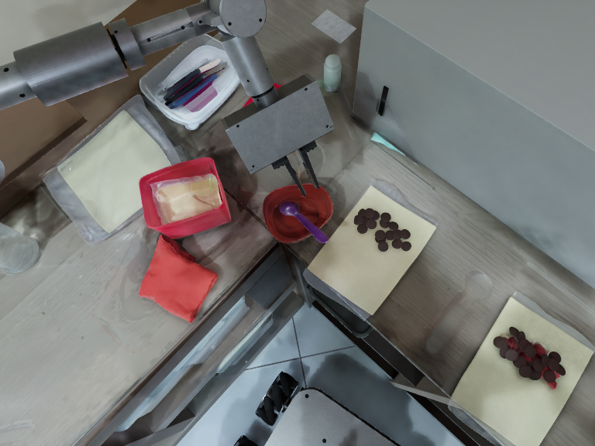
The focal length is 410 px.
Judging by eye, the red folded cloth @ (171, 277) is 81.9 centimetres from the camera.
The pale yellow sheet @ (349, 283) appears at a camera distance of 82.2 centimetres.
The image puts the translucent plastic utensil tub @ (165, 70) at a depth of 98.8 centimetres.
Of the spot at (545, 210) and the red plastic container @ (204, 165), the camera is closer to the spot at (545, 210).
